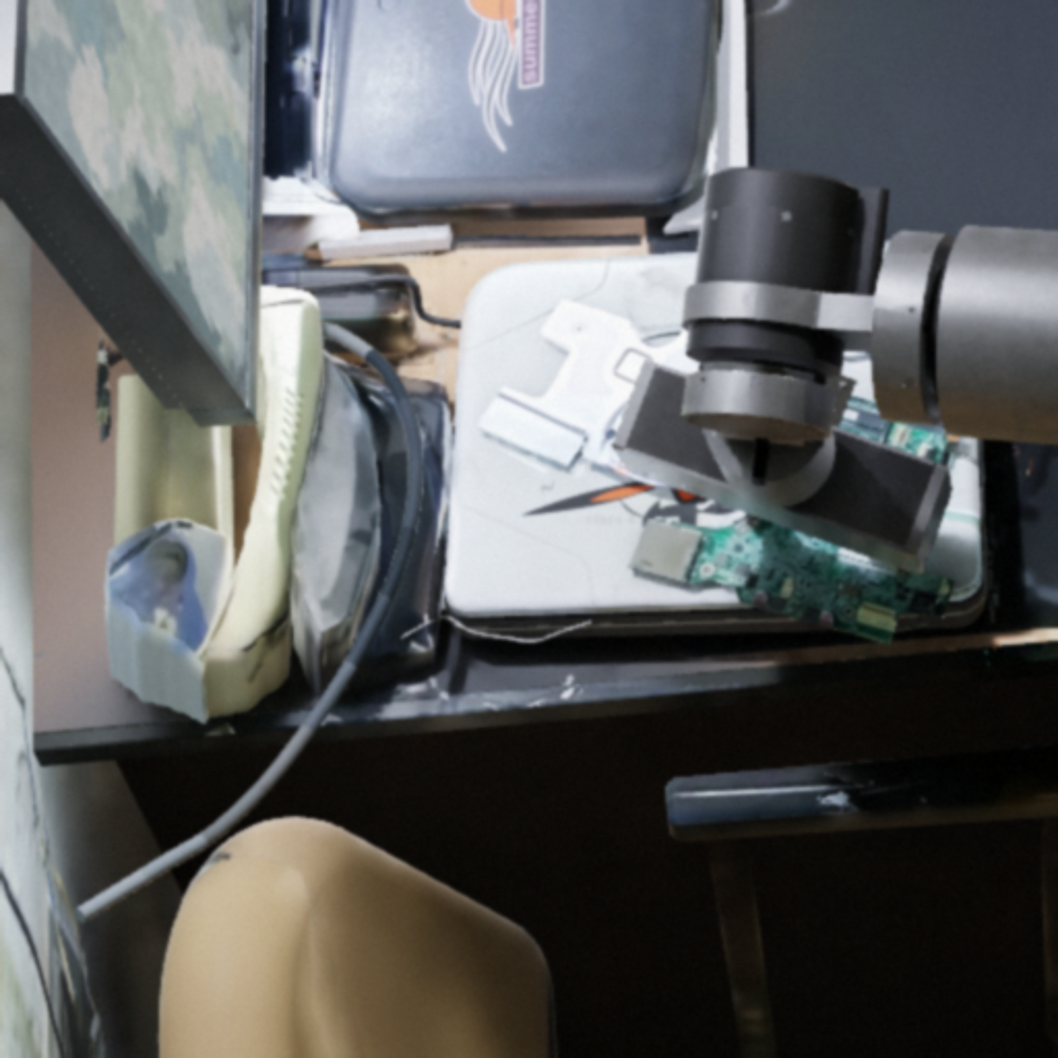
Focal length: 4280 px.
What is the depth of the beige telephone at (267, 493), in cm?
213.0
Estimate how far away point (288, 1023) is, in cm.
187.1
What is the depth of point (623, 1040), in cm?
270.7
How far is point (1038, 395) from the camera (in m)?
1.712
